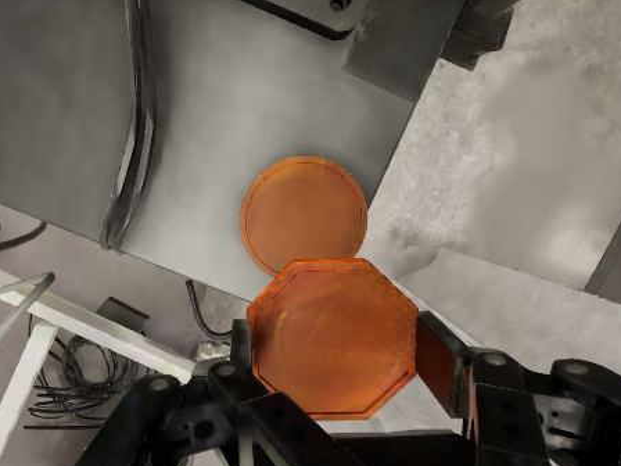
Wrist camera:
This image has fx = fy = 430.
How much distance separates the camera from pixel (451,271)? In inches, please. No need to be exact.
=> ~39 in
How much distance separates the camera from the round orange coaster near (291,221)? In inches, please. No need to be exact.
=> ~9 in
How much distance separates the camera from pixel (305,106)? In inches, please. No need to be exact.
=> ~9 in
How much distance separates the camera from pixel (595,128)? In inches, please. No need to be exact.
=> ~46 in
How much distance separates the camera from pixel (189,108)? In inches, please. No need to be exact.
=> ~9 in
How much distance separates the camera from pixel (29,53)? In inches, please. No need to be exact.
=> ~8 in
